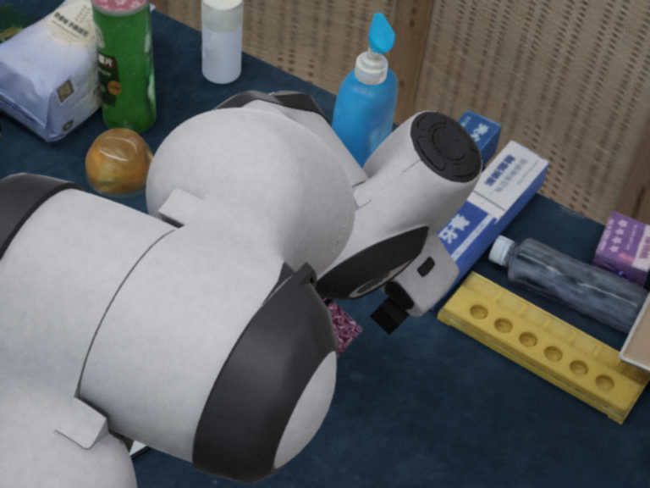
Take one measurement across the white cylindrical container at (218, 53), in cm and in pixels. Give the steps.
Actual size ≈ 5.0 cm
Edges: (202, 53), (241, 53)
Apparent size = 241 - 202 = 39 px
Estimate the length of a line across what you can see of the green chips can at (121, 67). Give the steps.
Actual size ≈ 6.6 cm
Edges: (98, 69), (153, 66)
Apparent size = sqrt((153 - 98)^2 + (69 - 66)^2) = 55 px
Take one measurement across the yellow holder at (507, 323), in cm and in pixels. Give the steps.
Actual size ≈ 23.4 cm
Edges: (454, 292), (637, 398)
Apparent size = sqrt((637 - 454)^2 + (398 - 292)^2) = 211 px
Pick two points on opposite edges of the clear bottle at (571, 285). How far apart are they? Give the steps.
Actual size ≈ 5.2 cm
Edges: (564, 304), (582, 262)
Apparent size = sqrt((582 - 564)^2 + (304 - 262)^2) = 46 px
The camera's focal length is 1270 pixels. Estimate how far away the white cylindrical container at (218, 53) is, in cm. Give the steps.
Distance from the camera = focal length * actual size / apparent size = 1270 * 5.0 / 39 = 162.8 cm
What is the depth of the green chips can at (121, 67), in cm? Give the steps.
Distance from the camera = focal length * actual size / apparent size = 1270 * 6.6 / 55 = 152.4 cm
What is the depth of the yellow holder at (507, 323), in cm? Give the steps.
Distance from the camera = focal length * actual size / apparent size = 1270 * 23.4 / 211 = 140.8 cm
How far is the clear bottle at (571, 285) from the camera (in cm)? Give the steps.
Distance from the camera = focal length * actual size / apparent size = 1270 * 5.2 / 46 = 143.6 cm
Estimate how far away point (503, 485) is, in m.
1.340
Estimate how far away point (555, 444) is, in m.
1.375
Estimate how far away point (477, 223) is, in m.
1.505
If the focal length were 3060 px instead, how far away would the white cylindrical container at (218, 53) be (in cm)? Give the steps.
Distance from the camera = focal length * actual size / apparent size = 3060 * 5.0 / 39 = 392.3 cm
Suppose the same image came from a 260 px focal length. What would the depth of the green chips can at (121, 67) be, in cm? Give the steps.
Distance from the camera = focal length * actual size / apparent size = 260 * 6.6 / 55 = 31.2 cm
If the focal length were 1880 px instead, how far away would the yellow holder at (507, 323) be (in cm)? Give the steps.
Distance from the camera = focal length * actual size / apparent size = 1880 * 23.4 / 211 = 208.5 cm
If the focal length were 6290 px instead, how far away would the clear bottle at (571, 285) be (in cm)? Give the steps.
Distance from the camera = focal length * actual size / apparent size = 6290 * 5.2 / 46 = 711.0 cm
